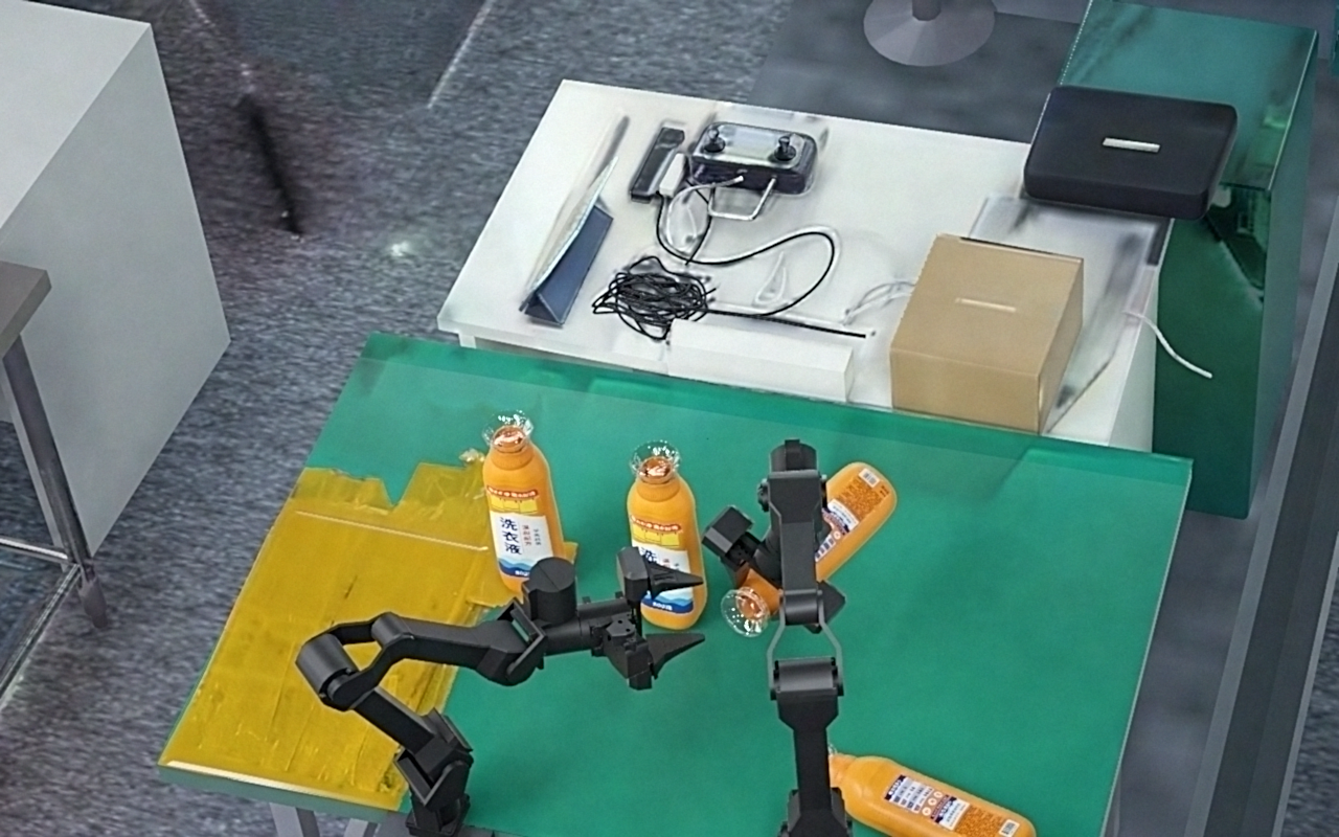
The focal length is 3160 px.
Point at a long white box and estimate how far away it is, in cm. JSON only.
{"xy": [835, 385], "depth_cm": 438.8}
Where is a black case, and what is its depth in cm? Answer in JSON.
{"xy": [1177, 146], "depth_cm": 463.6}
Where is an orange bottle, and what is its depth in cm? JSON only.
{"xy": [509, 494], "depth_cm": 404.5}
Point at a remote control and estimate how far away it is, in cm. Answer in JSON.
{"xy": [725, 141], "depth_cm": 474.4}
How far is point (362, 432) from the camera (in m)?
4.426
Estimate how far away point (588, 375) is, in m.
4.467
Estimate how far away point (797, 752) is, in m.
3.609
